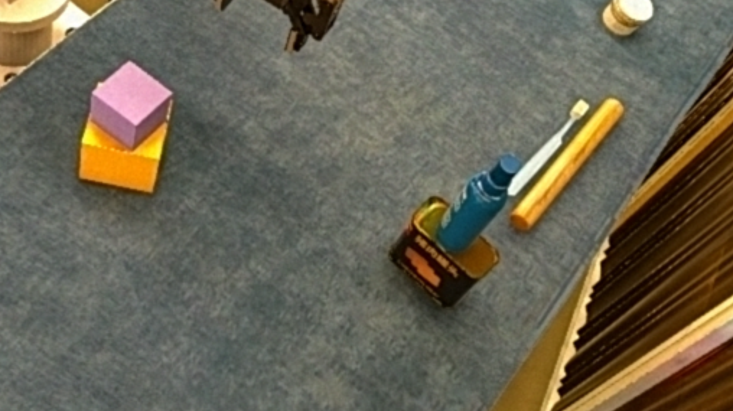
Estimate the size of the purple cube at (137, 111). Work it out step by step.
Real size ≈ 6.9 cm
Endpoints: (101, 84), (159, 128)
Apparent size = √((159 − 101)² + (128 − 84)²) = 73 px
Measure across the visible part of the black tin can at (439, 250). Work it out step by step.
Real size ≈ 9.4 cm
Endpoints: (408, 222), (476, 284)
Apparent size = √((476 − 408)² + (284 − 222)²) = 92 px
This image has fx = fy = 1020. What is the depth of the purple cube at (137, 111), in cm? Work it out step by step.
Distance from the camera = focal length × real size / apparent size = 1020 × 6.9 / 73 = 96.4 cm
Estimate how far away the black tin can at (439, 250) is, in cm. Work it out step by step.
Distance from the camera = focal length × real size / apparent size = 1020 × 9.4 / 92 = 104.2 cm
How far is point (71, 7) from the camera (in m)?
1.67
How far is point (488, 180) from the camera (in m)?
0.94
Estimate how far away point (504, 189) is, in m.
0.94
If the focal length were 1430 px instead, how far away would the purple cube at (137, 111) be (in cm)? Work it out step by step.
Distance from the camera = focal length × real size / apparent size = 1430 × 6.9 / 73 = 135.2 cm
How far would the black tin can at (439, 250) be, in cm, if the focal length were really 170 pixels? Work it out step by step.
Distance from the camera = focal length × real size / apparent size = 170 × 9.4 / 92 = 17.4 cm
